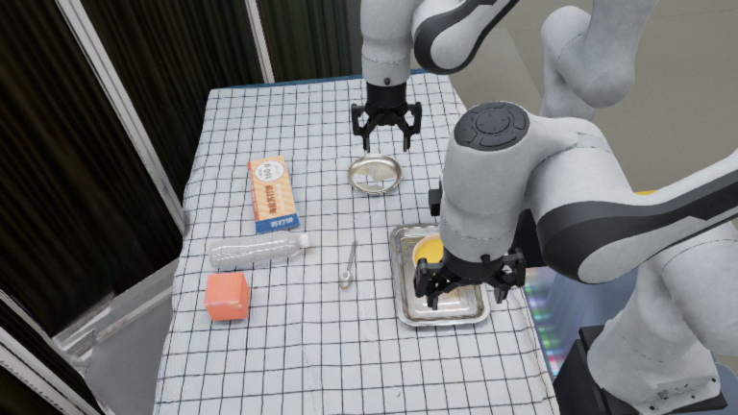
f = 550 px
depth reading for the clear water bottle located at (285, 247): 117.4 cm
range delta the silver dish located at (381, 169) minus the grey spoon located at (348, 274): 20.3 cm
farther of the surface at (173, 392) and the surface at (244, 235): The surface at (244, 235)
sensor-to-red orange cube located at (227, 301) distance: 107.2 cm
the surface at (491, 19) depth value: 83.9 cm
depth at the surface at (481, 313): 108.7 cm
line length the clear water bottle located at (285, 247) to the grey spoon located at (348, 274): 14.6 cm
the surface at (178, 336) depth from viewpoint: 109.8 cm
